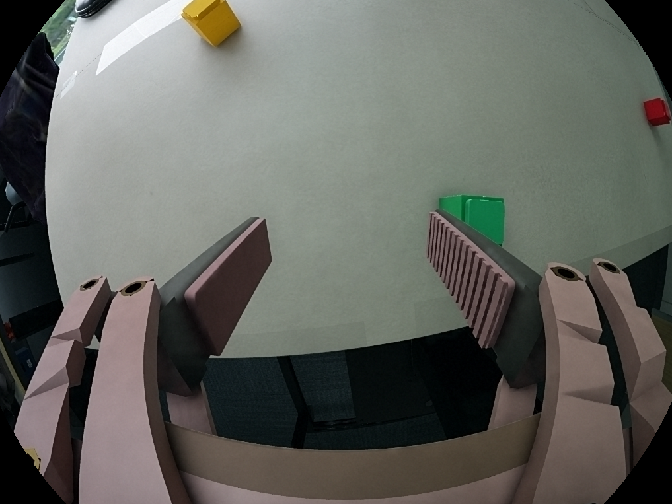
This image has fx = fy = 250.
Find the distance between the yellow cube located at <217, 22> and the camera. A rough figure will do. Tell me briefly.
Looking through the camera, the yellow cube located at <217, 22> is about 13 centimetres away.
Find the distance between the surface at <100, 200> and the camera. A rough figure will do. Tell me briefly.
Looking through the camera, the surface at <100, 200> is about 18 centimetres away.
Find the distance between the surface at <369, 88> and the camera. A rough figure will do. Tell me briefly.
Looking through the camera, the surface at <369, 88> is about 16 centimetres away.
Find the distance between the surface at <544, 84> and the camera. A rough figure will do. Tell me briefly.
Looking through the camera, the surface at <544, 84> is about 15 centimetres away.
Find the distance between the surface at <345, 183> and the camera. A rough figure will do. Tell me briefly.
Looking through the camera, the surface at <345, 183> is about 17 centimetres away.
